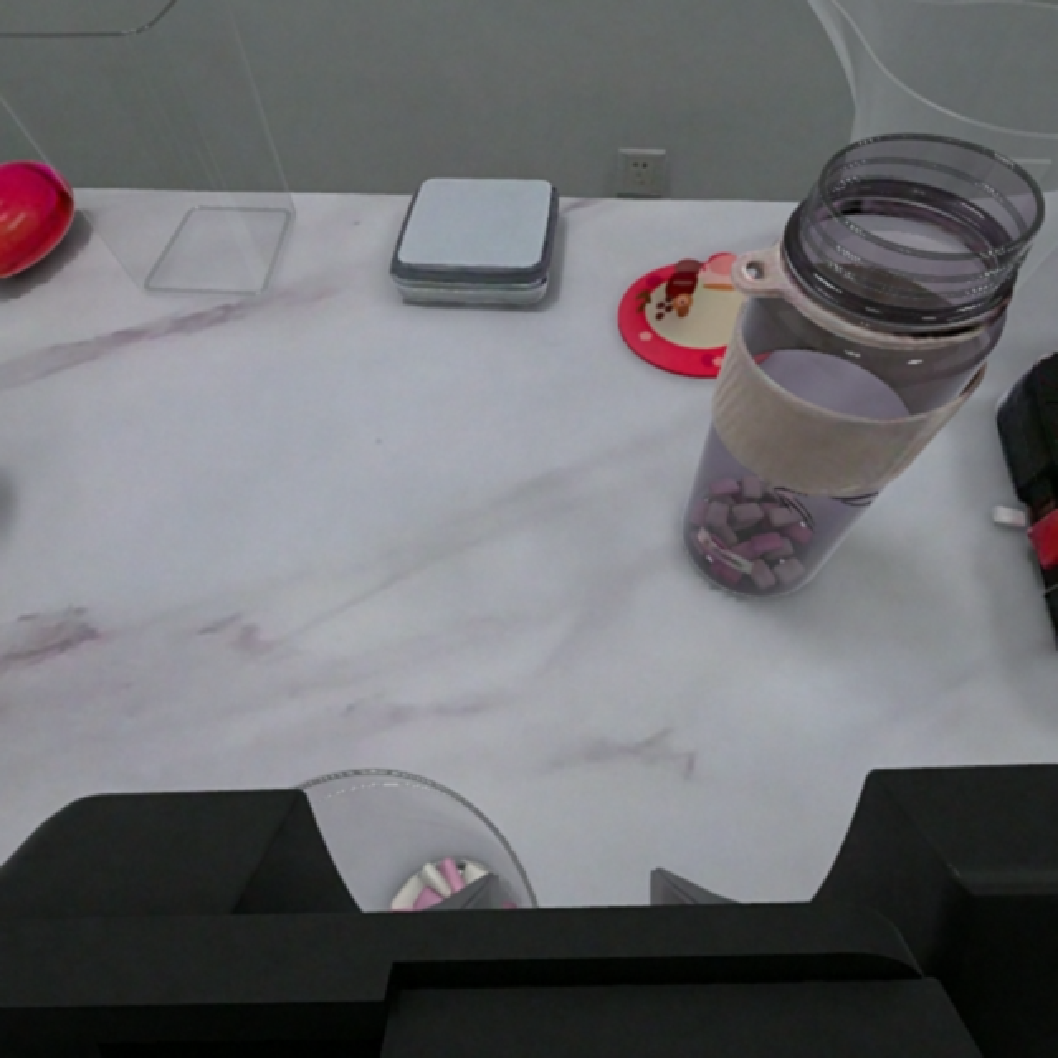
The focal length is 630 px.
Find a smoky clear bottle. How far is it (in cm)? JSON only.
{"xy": [852, 381], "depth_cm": 19.3}
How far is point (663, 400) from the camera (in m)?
0.407
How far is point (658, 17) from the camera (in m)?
0.994
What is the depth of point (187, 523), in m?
0.375
